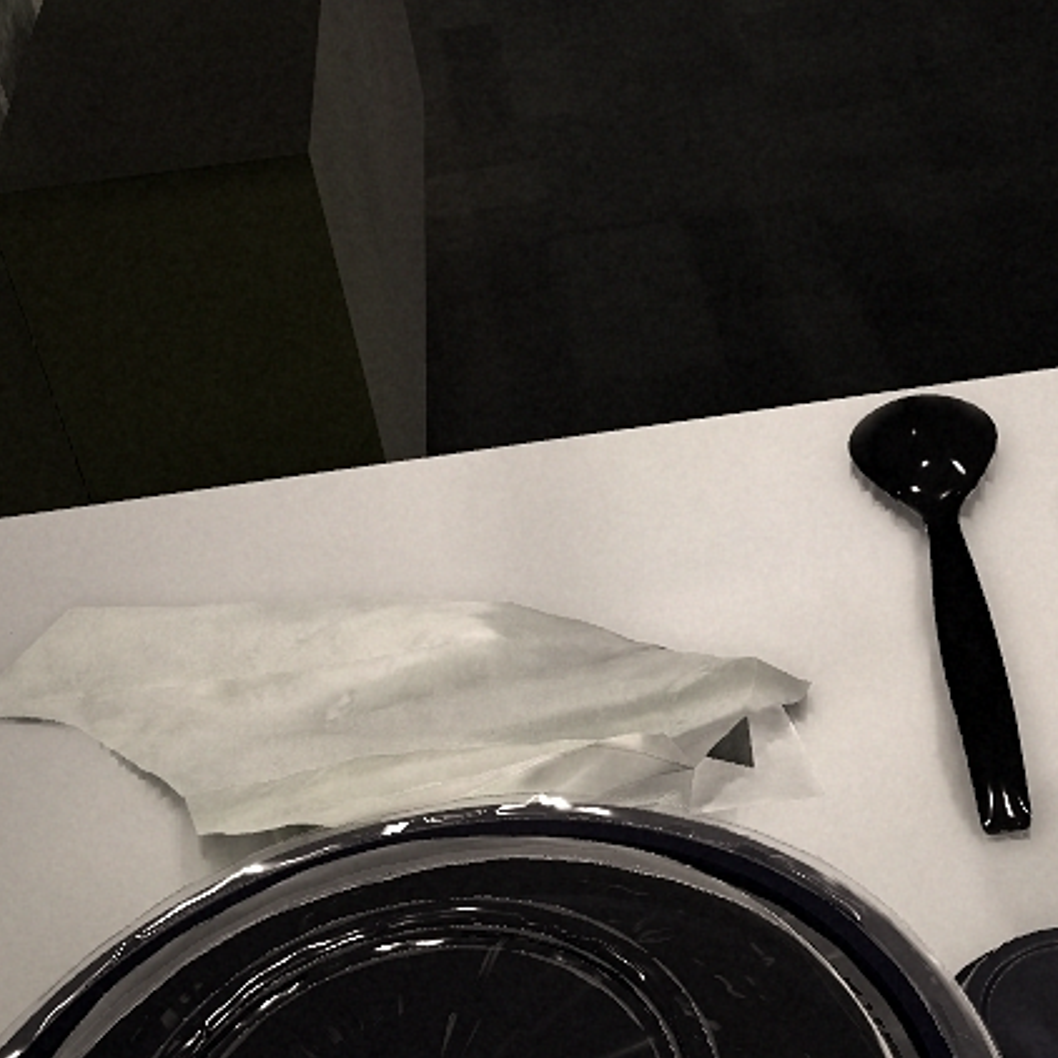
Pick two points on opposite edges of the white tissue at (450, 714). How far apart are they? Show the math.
Real size ≈ 25.2 cm
Opposite edges: (80, 728), (791, 702)
Size in the image = √((791 - 80)² + (728 - 702)²) = 711 px
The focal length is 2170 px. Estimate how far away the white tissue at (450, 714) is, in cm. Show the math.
Depth = focal length × real size / size in the image = 2170 × 25.2 / 711 = 76.9 cm
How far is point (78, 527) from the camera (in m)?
0.851
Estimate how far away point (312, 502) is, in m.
0.854
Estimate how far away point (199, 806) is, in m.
0.707
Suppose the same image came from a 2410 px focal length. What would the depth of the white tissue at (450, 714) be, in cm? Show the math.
Depth = focal length × real size / size in the image = 2410 × 25.2 / 711 = 85.4 cm
